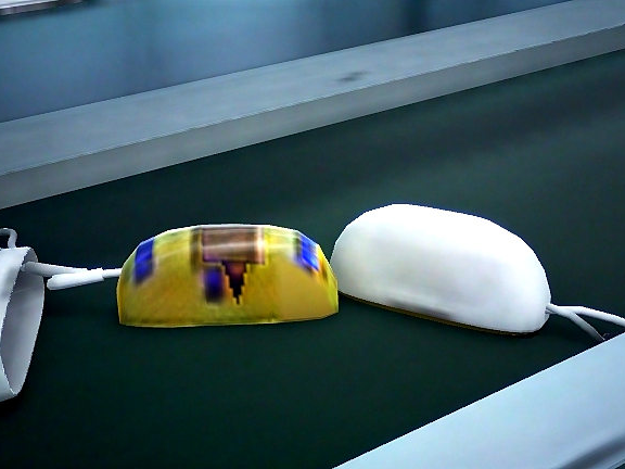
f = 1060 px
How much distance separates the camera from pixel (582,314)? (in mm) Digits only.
411
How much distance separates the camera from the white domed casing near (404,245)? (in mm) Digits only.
423
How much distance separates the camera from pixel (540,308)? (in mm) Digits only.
410
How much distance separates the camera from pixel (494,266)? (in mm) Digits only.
407
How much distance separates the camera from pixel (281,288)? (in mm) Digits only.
424
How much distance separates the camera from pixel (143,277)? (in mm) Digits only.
422
